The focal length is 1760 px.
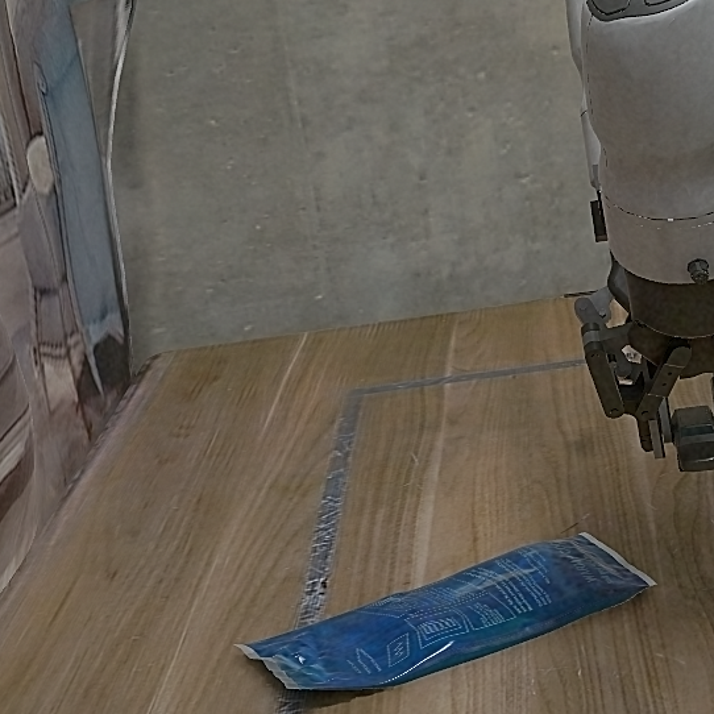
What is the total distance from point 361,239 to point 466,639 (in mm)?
829

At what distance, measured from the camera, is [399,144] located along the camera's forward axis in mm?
1915

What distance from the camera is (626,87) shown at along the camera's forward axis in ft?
2.878

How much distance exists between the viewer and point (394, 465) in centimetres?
155.1

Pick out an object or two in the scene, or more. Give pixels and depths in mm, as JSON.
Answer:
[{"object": "grey toy car", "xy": [700, 427], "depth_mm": 1116}]

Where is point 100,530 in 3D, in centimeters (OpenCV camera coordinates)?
(-22.2, 15.0, 152.6)

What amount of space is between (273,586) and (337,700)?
197 mm

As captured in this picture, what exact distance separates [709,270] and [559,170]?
38.08 inches

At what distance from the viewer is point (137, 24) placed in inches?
75.10

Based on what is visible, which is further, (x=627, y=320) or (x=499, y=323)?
(x=499, y=323)

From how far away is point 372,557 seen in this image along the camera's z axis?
1377 millimetres

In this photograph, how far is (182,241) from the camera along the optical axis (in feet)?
6.500

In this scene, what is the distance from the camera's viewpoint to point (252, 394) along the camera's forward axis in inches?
70.94

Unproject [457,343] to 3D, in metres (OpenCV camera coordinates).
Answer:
(0.106, -0.015, 1.845)

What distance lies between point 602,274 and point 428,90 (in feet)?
0.914

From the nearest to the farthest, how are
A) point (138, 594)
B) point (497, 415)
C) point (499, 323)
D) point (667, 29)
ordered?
point (667, 29)
point (138, 594)
point (497, 415)
point (499, 323)

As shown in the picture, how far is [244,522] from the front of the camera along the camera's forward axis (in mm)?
1488

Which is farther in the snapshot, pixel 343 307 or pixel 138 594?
pixel 343 307
